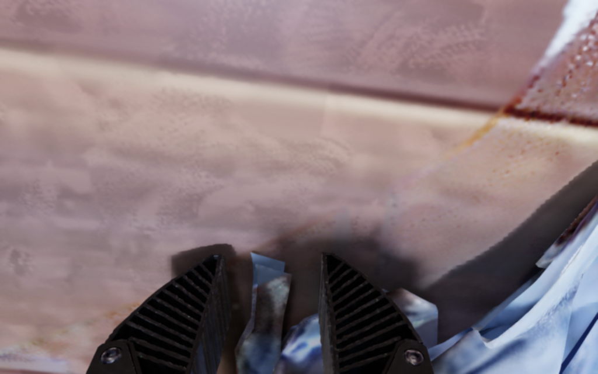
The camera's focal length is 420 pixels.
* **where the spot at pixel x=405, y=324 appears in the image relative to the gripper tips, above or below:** Below
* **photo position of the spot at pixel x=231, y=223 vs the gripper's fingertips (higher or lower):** Higher
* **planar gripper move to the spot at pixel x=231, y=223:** Left by 1.6 cm and up by 2.0 cm
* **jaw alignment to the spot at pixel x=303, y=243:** Right by 1.1 cm and up by 1.1 cm
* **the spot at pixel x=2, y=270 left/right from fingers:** Left by 10.9 cm
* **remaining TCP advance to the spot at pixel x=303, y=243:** 0.8 cm
